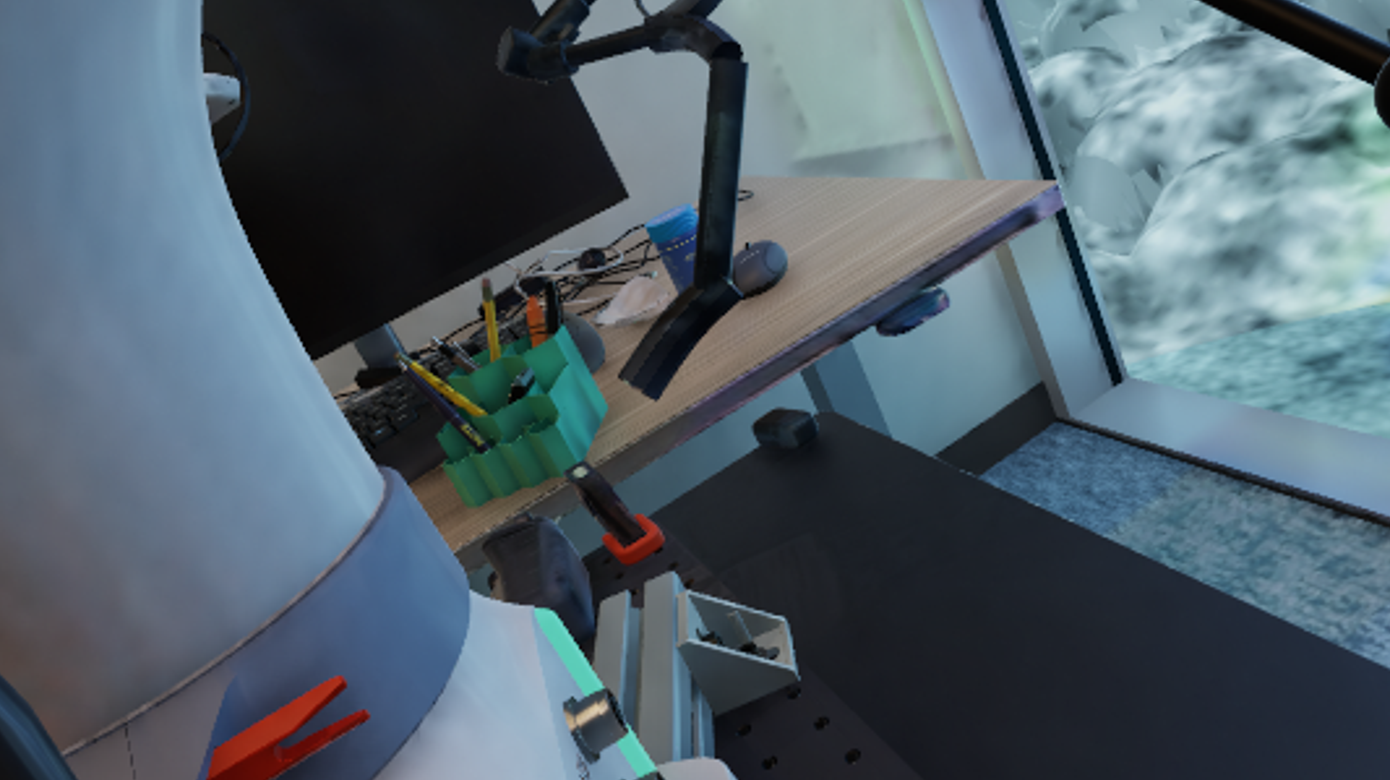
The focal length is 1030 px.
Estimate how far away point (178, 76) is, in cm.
21.1
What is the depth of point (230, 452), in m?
0.207
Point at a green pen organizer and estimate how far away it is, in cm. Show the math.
Pixel: (551, 429)
Edges: (440, 442), (596, 387)
Size in pixels = sqrt((596 - 440)^2 + (442 - 387)^2) = 165 px
Actual size ≈ 13.5 cm
Depth = focal length * actual size / size in pixels = 1030 * 13.5 / 165 = 84.3 cm
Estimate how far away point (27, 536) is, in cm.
18.3
